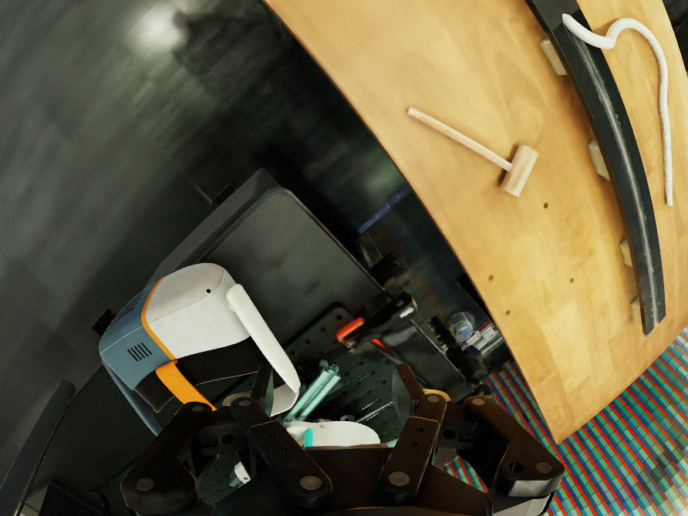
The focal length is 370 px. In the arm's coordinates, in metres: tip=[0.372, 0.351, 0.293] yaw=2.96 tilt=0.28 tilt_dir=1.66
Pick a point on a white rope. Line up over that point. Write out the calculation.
White rope: pixel (588, 36)
Spot straight below the gripper: (306, 232)
Error right in the image ≈ 0.322 m
Error up in the image ≈ 0.250 m
Image right, in the arm's axes = (cos(yaw), sin(yaw)) = (cos(2.96), sin(2.96)) = (-0.984, 0.181)
Image up, in the arm's axes = (-sin(yaw), cos(yaw)) = (-0.181, -0.984)
Move = error right × image right + error up × image up = 0.322 × (-0.984, 0.181) + 0.250 × (-0.181, -0.984) = (-0.362, -0.188) m
Target = tip + move = (0.372, 0.351) + (-0.362, -0.188) = (0.010, 0.163) m
Distance to move = √((-0.362)² + (-0.188)²) = 0.408 m
Lined up to begin with (within 0.02 m)? 0.408 ≥ 0.02, so no
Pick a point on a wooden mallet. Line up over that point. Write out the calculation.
Wooden mallet: pixel (518, 179)
Spot straight below the gripper: (306, 232)
Error right in the image ≈ 0.258 m
Error up in the image ≈ 0.062 m
Image right, in the arm's axes = (cos(yaw), sin(yaw)) = (cos(2.96), sin(2.96)) = (-0.984, 0.181)
Image up, in the arm's axes = (-sin(yaw), cos(yaw)) = (-0.181, -0.984)
Move = error right × image right + error up × image up = 0.258 × (-0.984, 0.181) + 0.062 × (-0.181, -0.984) = (-0.265, -0.014) m
Target = tip + move = (0.372, 0.351) + (-0.265, -0.014) = (0.107, 0.337) m
Distance to move = √((-0.265)² + (-0.014)²) = 0.265 m
Lined up to begin with (within 0.02 m)? 0.265 ≥ 0.02, so no
